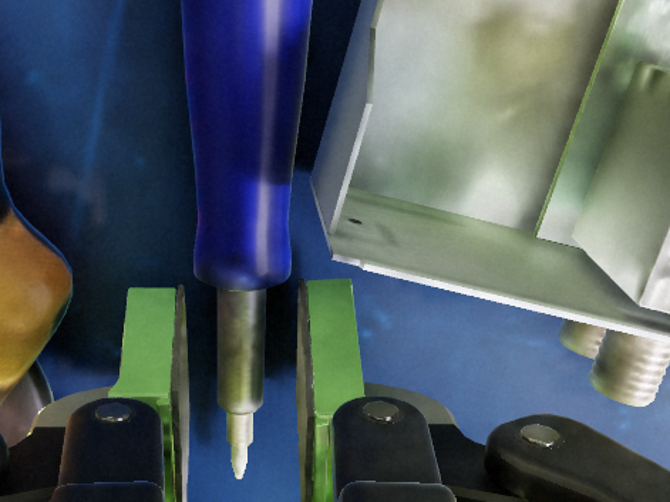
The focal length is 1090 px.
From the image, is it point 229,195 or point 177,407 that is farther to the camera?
point 229,195

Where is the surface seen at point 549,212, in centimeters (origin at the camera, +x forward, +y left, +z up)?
(17.2, -3.3, 0.6)

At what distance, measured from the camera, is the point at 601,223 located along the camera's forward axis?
0.536 ft

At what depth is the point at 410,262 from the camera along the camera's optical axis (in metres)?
0.143

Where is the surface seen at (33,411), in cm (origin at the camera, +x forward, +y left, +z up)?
(17.3, 4.9, -2.6)

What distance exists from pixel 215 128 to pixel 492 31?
0.045 m

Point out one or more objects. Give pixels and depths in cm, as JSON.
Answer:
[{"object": "blue handled screwdriver", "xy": [241, 71], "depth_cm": 15.2}]

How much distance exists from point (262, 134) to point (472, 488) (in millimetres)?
59

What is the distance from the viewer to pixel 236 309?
6.72 inches

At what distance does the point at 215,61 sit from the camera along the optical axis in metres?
0.152

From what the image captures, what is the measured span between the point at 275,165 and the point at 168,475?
0.159 ft

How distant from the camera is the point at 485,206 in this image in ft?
0.581

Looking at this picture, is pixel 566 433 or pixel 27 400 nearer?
pixel 566 433

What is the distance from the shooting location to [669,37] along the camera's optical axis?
0.165m

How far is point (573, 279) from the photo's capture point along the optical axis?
0.158 m

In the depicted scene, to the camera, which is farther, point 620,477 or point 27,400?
point 27,400

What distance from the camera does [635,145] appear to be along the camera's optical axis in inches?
6.26

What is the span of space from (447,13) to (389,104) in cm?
1.6
